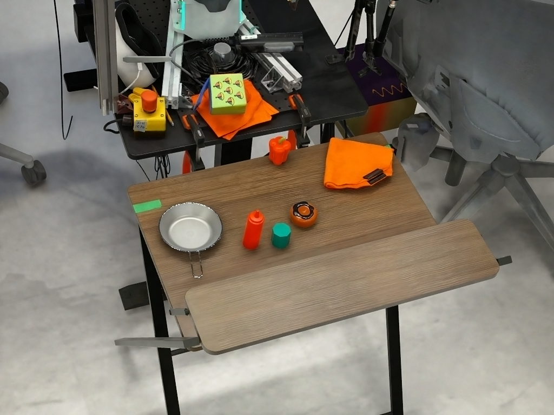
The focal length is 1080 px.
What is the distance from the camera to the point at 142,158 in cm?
246.8

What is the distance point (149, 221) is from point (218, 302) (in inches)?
14.11

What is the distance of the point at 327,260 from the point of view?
214.5cm

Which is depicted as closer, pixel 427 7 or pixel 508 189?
pixel 427 7

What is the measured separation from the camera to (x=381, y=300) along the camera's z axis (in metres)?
2.10

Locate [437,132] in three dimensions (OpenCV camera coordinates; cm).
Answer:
(48.0, -22.4, 323.8)

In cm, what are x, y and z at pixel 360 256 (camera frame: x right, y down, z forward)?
(16.6, 9.8, 216.0)

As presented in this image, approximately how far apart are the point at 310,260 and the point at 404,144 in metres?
1.21

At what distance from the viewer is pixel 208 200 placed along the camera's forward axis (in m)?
2.39

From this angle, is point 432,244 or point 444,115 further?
point 444,115

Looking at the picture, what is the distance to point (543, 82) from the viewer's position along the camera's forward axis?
2688 millimetres

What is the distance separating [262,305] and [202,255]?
0.907ft

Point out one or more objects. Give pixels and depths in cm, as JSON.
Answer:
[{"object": "yellow emergency stop box", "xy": [149, 124], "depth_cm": 246.8}, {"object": "orange cloth", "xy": [344, 156], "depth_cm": 249.5}, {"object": "red squeeze bottle", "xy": [251, 235], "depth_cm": 227.6}, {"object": "bell pepper", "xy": [276, 155], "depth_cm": 245.2}, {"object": "silver pan", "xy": [184, 232], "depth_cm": 232.6}]

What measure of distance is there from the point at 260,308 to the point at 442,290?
0.37 meters

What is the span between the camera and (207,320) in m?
2.03

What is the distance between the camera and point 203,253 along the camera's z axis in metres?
2.29

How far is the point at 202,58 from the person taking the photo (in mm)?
2603

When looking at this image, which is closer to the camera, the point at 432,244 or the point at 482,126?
the point at 432,244
